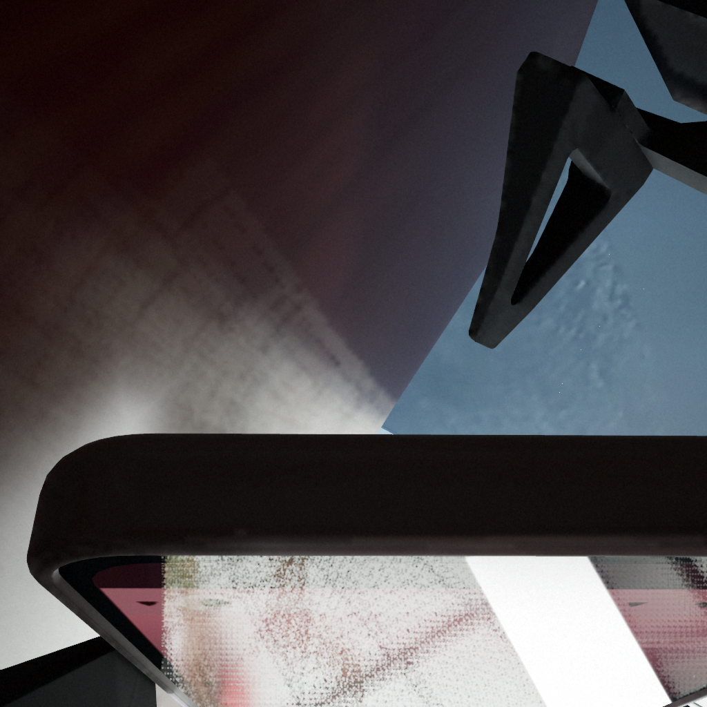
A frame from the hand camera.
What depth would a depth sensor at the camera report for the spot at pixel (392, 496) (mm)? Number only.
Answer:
57
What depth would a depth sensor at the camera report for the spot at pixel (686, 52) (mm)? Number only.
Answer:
216
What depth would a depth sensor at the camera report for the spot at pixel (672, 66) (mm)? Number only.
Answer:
232
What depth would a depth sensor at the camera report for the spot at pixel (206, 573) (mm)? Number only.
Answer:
62
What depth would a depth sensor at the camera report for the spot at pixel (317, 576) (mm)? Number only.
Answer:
62
